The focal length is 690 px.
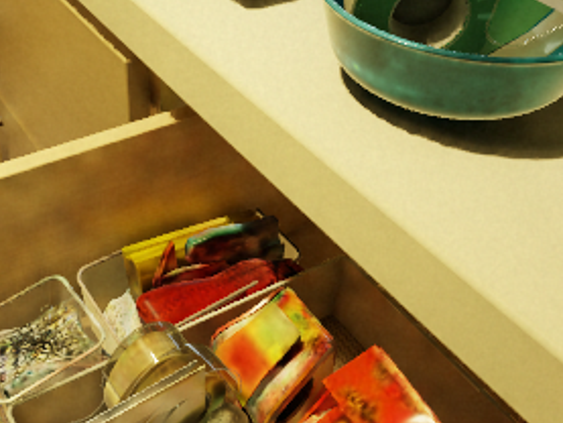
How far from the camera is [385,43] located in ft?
0.85

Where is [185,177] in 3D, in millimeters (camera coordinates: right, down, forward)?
(-61, -21, 433)

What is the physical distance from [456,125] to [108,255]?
0.23 meters

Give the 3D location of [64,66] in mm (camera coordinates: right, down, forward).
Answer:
(-163, -109, 505)

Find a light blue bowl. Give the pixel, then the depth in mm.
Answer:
(448, 96), 266 mm

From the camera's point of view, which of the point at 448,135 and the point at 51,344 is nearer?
the point at 448,135

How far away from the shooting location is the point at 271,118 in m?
0.29

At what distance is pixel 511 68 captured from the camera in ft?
0.83

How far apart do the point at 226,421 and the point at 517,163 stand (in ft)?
0.64

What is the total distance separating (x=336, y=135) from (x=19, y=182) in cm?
17.9

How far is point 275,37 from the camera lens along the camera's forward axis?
0.34 meters

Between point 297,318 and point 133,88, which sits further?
point 133,88

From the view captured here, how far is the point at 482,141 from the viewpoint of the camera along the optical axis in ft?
0.94

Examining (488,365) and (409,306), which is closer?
(488,365)

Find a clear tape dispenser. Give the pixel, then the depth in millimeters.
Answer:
(204, 381), 343 millimeters

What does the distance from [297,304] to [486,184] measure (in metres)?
0.15

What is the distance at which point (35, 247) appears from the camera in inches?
15.36

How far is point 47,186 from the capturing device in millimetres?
370

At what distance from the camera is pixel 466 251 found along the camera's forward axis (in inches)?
9.35
